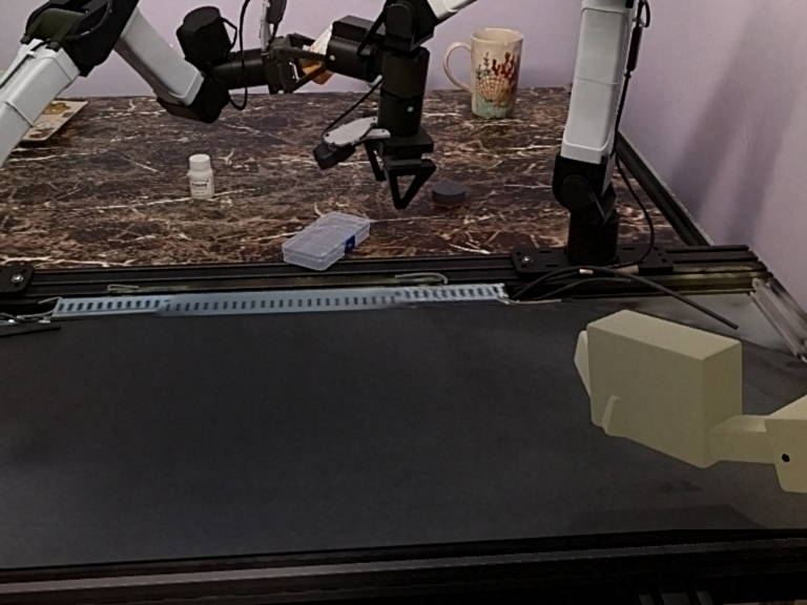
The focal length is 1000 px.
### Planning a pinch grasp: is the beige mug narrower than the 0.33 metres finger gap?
Yes.

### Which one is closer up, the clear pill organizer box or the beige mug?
clear pill organizer box

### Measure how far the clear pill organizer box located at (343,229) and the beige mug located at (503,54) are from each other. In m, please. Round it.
0.6

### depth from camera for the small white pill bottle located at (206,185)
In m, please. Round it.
1.4

